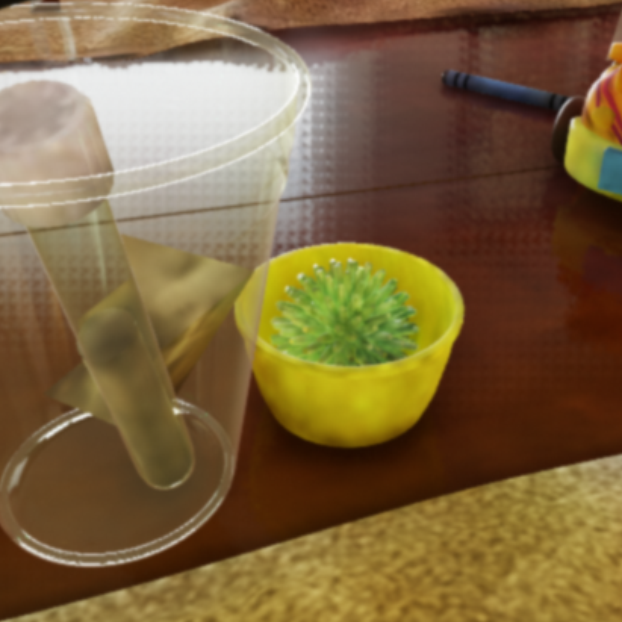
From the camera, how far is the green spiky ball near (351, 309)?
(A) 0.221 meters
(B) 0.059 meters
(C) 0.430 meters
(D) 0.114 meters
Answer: A
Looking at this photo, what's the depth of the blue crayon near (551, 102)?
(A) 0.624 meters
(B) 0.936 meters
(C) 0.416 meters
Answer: C
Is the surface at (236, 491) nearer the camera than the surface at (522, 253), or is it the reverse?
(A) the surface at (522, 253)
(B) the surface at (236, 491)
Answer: B
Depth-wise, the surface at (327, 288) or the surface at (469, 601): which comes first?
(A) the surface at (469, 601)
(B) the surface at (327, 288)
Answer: A
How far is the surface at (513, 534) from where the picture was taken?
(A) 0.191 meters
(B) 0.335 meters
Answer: A
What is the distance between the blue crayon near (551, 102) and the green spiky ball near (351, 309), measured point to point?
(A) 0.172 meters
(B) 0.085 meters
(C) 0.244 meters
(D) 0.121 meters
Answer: C
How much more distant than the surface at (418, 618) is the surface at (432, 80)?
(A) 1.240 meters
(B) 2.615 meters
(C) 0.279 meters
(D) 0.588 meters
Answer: C
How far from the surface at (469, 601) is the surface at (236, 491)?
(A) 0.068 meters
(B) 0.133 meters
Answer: A
